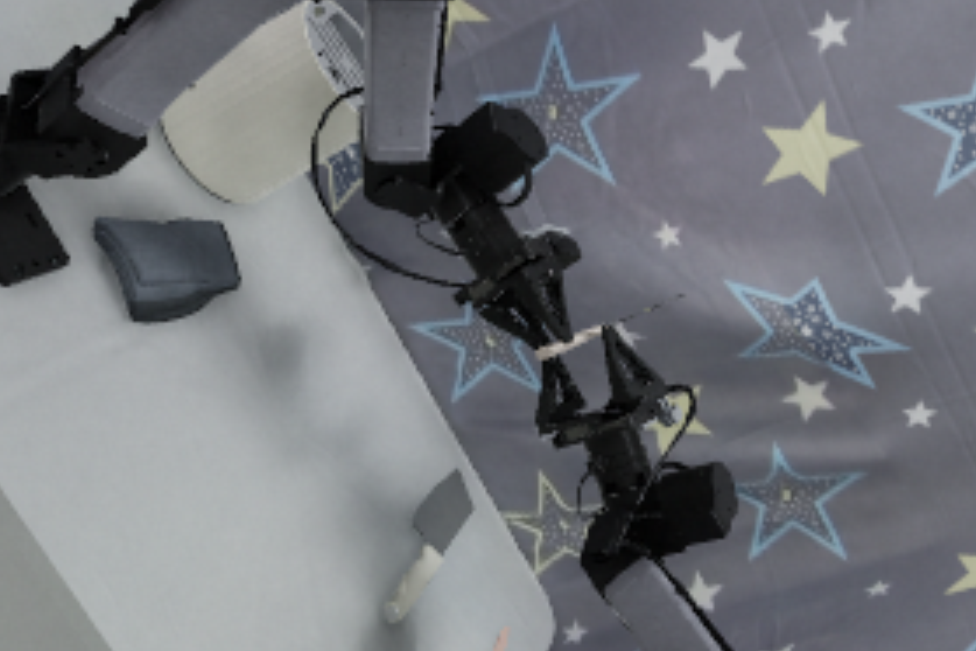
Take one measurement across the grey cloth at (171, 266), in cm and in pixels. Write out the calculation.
True size ~ 9.3 cm
Edges: (156, 220), (187, 314)
Size in the image = sqrt((187 - 156)**2 + (314 - 220)**2) = 99 px
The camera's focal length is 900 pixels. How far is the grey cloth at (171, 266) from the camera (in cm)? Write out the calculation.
Depth = focal length * true size / size in the image = 900 * 9.3 / 99 = 84.5 cm
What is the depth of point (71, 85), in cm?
65.7
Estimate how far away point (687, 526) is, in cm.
83.4
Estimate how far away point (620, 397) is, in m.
0.849
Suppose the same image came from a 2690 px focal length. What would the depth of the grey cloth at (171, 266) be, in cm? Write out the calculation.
Depth = focal length * true size / size in the image = 2690 * 9.3 / 99 = 252.7 cm
